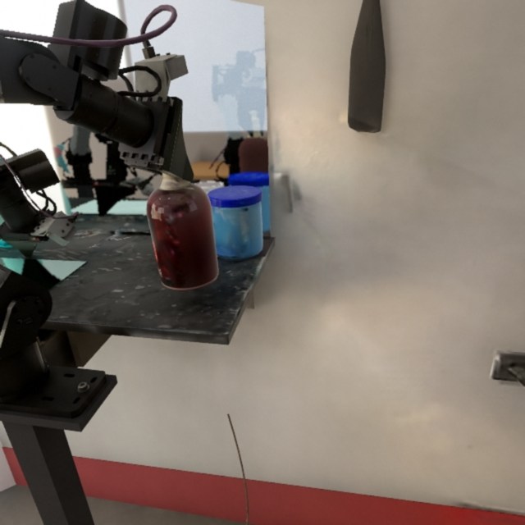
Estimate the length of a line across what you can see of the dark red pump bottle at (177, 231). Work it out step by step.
True size ≈ 9.6 cm
Edges: (151, 235), (213, 227)
Size in pixels = √((213 − 151)² + (235 − 227)²) = 63 px
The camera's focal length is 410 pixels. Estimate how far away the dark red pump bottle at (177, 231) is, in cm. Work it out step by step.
Distance = focal length × true size ÷ size in pixels = 410 × 9.6 ÷ 63 = 62.5 cm
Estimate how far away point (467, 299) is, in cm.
94.1
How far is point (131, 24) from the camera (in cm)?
83.4
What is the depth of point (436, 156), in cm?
83.0
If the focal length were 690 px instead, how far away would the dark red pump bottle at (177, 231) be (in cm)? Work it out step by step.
Distance = focal length × true size ÷ size in pixels = 690 × 9.6 ÷ 63 = 105.1 cm
